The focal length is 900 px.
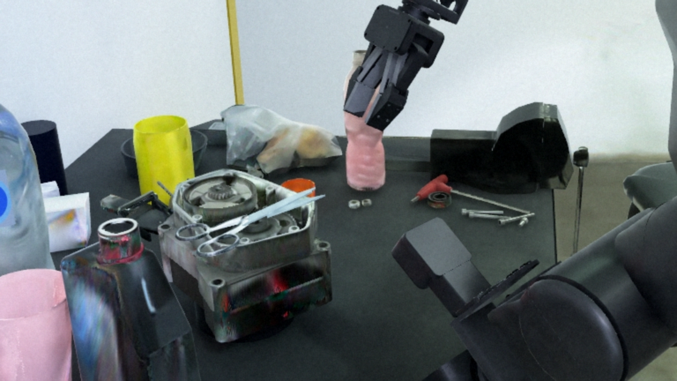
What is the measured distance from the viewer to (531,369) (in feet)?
1.882

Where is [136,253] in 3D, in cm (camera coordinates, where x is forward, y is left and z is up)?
(79.7, 17.9, -5.6)

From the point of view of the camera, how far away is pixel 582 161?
1336 mm

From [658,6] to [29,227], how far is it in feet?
2.340

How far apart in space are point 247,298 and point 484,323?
1.018ft

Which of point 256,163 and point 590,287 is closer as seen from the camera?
point 590,287

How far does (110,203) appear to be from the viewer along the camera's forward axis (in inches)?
43.18

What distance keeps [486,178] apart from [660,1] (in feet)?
1.525

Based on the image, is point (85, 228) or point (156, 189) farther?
point (156, 189)

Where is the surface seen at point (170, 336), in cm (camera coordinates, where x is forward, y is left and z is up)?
(80.5, 15.0, -13.1)

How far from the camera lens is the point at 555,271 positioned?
0.534m

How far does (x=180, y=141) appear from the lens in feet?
4.282

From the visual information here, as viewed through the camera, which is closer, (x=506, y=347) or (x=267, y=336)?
(x=506, y=347)

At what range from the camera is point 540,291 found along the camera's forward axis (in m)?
0.530

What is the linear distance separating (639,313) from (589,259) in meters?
0.043

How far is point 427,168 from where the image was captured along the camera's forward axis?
1.385m

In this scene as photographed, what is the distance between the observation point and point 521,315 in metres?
0.553
